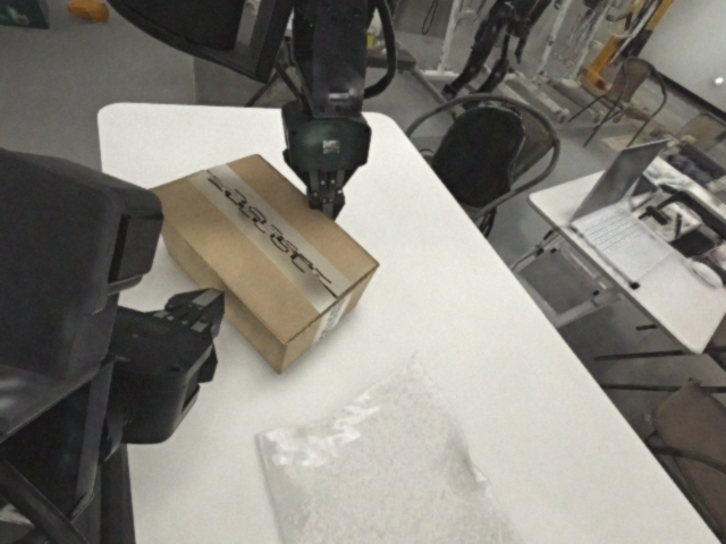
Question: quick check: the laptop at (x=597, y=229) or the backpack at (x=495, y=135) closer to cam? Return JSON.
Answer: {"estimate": "laptop"}

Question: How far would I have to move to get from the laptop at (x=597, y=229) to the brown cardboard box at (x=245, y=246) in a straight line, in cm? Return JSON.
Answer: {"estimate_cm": 106.0}

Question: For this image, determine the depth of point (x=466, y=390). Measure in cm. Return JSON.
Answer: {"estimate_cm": 39.0}

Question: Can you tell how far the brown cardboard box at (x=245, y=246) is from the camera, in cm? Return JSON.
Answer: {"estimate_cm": 29.2}

